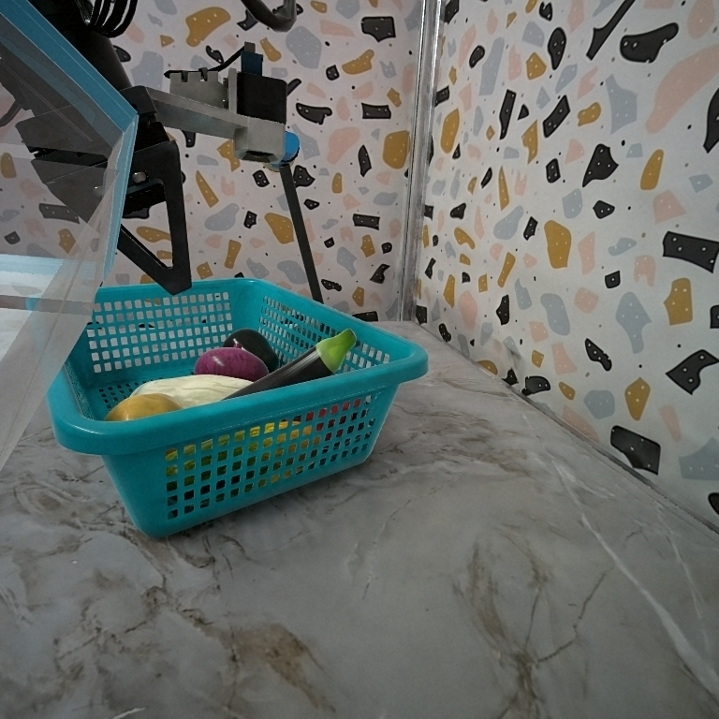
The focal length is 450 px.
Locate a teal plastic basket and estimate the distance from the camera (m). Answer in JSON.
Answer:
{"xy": [129, 446], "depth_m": 0.228}

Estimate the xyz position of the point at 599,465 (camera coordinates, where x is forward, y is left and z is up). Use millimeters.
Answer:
(421, -224, -99)

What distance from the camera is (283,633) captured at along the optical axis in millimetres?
245

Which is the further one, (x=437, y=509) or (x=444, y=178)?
(x=444, y=178)

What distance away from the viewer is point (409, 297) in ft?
2.934

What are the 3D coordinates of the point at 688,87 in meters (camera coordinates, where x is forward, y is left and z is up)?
(0.385, -0.280, 0.232)

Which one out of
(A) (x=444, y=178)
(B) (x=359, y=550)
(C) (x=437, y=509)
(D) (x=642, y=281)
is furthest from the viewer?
(A) (x=444, y=178)

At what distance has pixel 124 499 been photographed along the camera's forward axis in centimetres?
27.9

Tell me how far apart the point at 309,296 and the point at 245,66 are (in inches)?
22.98

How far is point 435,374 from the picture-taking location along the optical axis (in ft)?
1.997

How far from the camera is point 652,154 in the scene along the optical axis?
0.420 metres

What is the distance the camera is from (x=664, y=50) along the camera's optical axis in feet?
1.323

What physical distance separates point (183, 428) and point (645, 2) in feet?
1.774

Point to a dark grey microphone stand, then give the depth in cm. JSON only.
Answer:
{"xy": [309, 264], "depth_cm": 64.1}

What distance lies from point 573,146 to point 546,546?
42.7 centimetres

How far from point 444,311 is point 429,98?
0.363 m

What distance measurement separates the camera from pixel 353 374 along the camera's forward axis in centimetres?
31.2

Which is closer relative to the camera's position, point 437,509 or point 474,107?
point 437,509

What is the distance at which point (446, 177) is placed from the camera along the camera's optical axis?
0.753 metres
